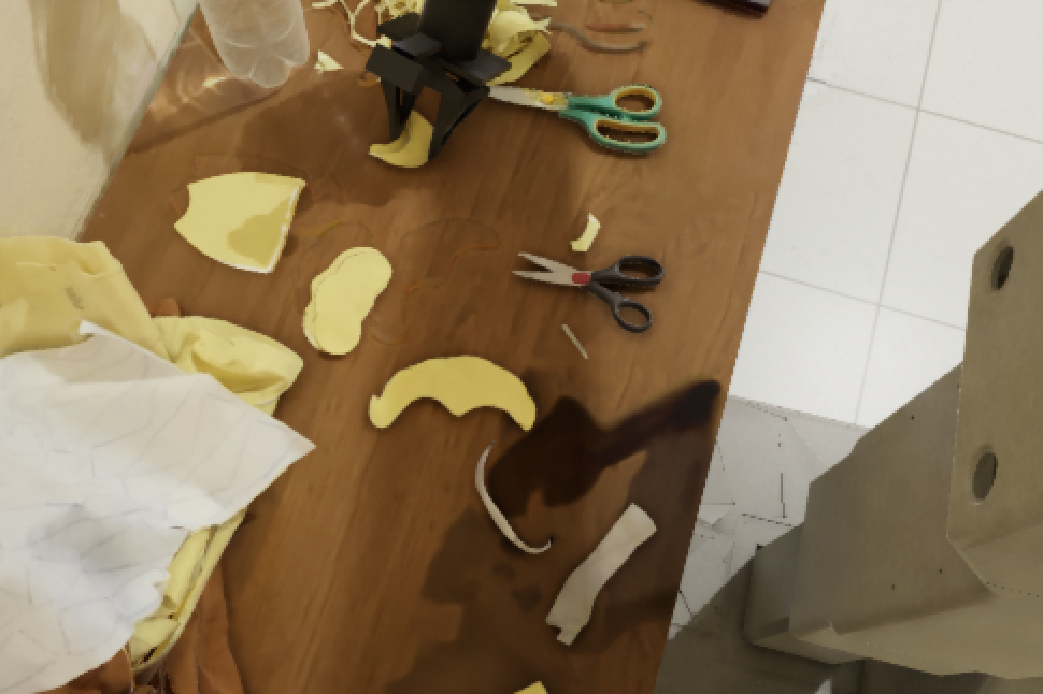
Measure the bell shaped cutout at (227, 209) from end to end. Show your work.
Actual size ≈ 9.6 cm
Edge pixels: (189, 197), (287, 230)
Size in the image = sqrt((287 - 189)^2 + (230 - 197)^2) = 103 px
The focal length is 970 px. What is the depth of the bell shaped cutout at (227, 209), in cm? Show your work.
Distance = focal length * actual size / size in the image = 970 * 9.6 / 103 = 90.4 cm
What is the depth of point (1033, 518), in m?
0.441
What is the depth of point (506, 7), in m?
0.935
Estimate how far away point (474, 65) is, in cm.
81.5
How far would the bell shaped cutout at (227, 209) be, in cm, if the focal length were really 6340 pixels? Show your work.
Distance = focal length * actual size / size in the image = 6340 * 9.6 / 103 = 590.9 cm
